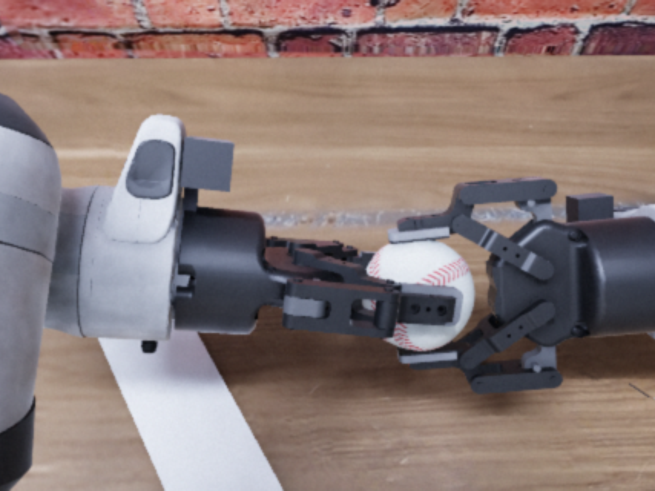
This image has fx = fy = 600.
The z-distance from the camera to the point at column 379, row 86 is 0.738m.
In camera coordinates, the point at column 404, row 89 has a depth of 0.734m.
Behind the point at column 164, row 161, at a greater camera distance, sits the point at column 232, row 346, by 0.230m.
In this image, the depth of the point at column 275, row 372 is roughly 0.529m.
